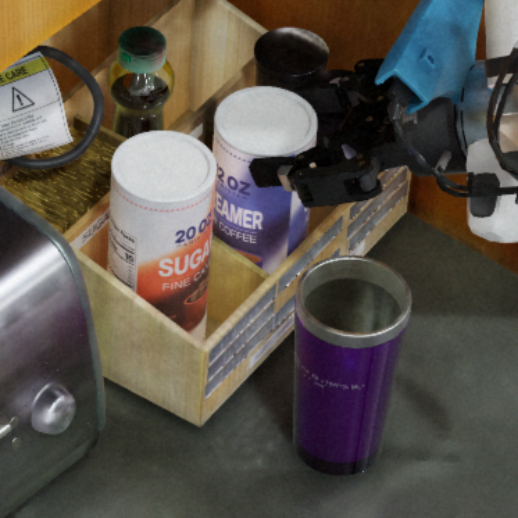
Q1. Could a parallel gripper set to 0.19 m close around the purple tumbler at (367, 303)?
[A] No [B] Yes
A1. B

Q2. Tell me how long the purple tumbler at (367, 303) is, end to end.
[A] 0.17 m [B] 0.09 m
A2. A

Q3. Roughly how far is the power cord at (17, 115) from the green capped jar at (134, 95) in the actual scene?
[A] 0.24 m [B] 0.12 m [C] 0.06 m [D] 0.03 m
A3. B

